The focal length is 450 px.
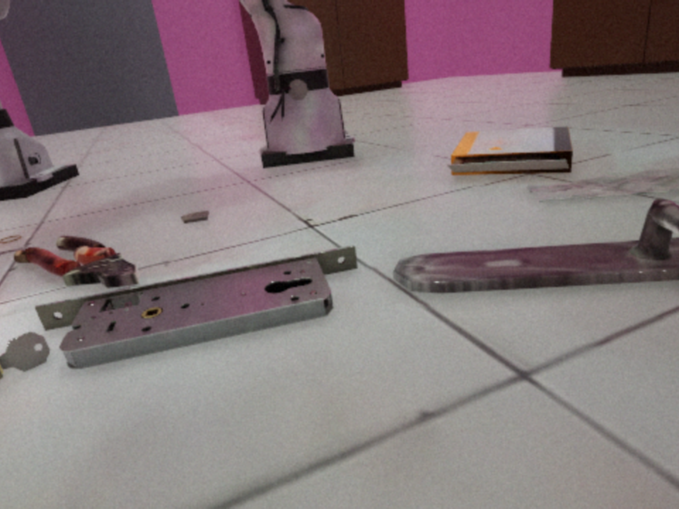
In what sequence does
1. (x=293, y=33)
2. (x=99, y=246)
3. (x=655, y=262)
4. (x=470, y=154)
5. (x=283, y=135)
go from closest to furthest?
(x=655, y=262)
(x=99, y=246)
(x=470, y=154)
(x=293, y=33)
(x=283, y=135)

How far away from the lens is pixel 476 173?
0.608m

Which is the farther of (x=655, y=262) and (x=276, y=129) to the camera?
(x=276, y=129)

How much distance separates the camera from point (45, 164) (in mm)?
956

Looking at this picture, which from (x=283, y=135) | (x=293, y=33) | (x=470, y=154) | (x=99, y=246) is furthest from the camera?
(x=283, y=135)

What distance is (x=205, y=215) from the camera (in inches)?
21.90

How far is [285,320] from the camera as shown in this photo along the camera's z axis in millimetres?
297

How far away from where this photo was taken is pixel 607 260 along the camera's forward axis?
1.024 feet

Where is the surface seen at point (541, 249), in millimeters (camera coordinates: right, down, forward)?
(152, -4, 342)

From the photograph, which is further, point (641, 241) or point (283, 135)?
point (283, 135)

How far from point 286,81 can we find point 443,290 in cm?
60.3

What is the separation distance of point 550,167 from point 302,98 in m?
0.437

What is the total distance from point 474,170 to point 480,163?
1.9cm

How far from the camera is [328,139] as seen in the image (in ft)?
2.733

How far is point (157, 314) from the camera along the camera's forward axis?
0.984 feet

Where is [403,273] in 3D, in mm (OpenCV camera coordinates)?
(47, 14, 330)

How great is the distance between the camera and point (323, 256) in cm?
35.8

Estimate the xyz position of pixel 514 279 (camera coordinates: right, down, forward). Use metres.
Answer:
(0.117, 0.017, 0.304)

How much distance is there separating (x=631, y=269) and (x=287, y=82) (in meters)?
0.647

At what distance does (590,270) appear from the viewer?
30.2 centimetres

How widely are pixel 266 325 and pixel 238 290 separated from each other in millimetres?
40

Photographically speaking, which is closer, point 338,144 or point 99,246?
point 99,246

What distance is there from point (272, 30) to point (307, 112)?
0.472ft
